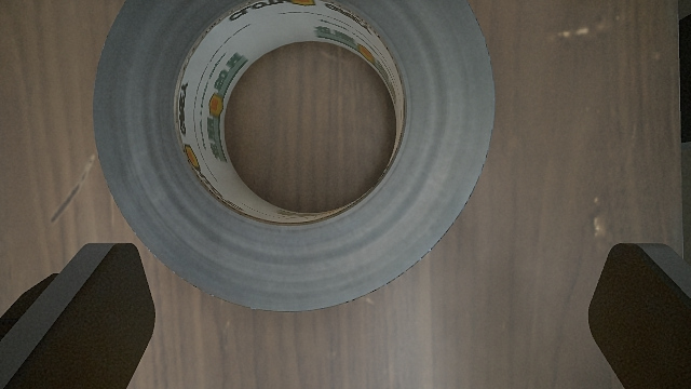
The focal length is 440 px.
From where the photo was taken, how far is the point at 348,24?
0.162m

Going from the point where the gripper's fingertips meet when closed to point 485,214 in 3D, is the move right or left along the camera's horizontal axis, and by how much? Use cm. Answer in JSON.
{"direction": "right", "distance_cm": 5.7}

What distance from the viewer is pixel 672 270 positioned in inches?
2.68

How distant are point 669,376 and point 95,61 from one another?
0.235 m

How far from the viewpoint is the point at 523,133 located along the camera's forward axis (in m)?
0.194

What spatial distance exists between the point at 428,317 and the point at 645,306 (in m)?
0.134

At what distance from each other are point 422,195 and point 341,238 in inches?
1.23

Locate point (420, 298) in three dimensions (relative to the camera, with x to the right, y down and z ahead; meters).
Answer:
(0.034, 0.047, 0.199)

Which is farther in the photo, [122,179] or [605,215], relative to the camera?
[605,215]

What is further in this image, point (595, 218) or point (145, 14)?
point (595, 218)

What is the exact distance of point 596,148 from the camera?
19.2 cm

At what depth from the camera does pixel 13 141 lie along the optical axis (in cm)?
20.9

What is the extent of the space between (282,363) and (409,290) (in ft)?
0.224

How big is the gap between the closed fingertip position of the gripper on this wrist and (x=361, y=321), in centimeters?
12.2

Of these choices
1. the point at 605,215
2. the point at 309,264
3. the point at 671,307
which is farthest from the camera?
the point at 605,215

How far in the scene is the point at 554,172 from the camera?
0.635 feet

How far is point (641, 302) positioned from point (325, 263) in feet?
0.320

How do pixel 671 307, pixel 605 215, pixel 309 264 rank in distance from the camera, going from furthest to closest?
pixel 605 215 > pixel 309 264 > pixel 671 307

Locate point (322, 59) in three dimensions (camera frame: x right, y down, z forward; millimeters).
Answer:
(-11, -61, 199)

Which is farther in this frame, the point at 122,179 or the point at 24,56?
the point at 24,56

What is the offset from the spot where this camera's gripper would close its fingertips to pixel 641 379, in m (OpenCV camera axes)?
(0.043, 0.016, -0.017)

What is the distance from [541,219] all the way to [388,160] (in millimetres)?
73

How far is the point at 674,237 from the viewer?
0.191 m

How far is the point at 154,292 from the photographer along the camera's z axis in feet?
0.678

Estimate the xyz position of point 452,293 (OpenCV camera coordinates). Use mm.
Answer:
(48, 44, 198)

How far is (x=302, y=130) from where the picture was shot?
0.200 m

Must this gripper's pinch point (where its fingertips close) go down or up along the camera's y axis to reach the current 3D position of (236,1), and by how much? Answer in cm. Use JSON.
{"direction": "up", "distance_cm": 8.0}
